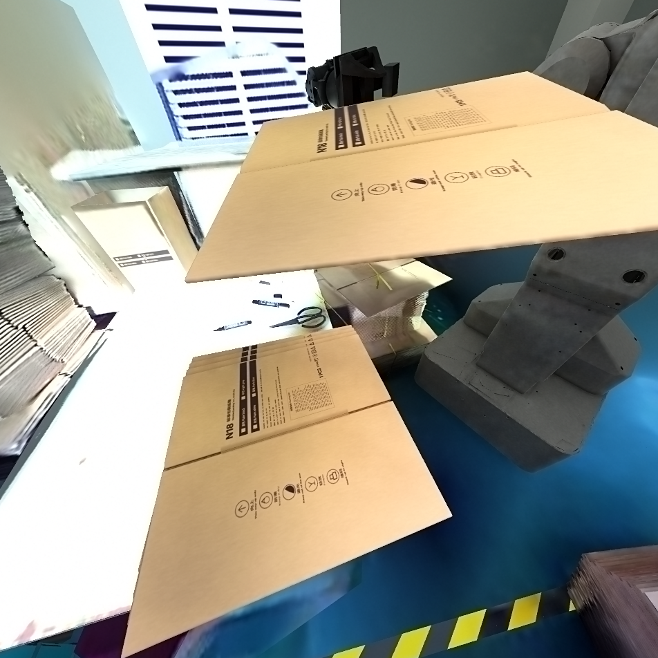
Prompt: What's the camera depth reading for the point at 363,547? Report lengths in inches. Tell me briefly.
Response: I'd estimate 12.5 inches.

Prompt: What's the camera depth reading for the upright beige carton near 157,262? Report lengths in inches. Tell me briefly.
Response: I'd estimate 32.0 inches.

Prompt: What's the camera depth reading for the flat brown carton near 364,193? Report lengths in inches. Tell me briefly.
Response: I'd estimate 8.8 inches.

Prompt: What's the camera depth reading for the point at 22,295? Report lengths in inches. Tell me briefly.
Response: I'd estimate 24.7 inches.

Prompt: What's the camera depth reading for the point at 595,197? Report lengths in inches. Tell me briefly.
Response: I'd estimate 6.6 inches.

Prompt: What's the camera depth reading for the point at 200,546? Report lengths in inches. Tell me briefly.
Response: I'd estimate 13.1 inches.

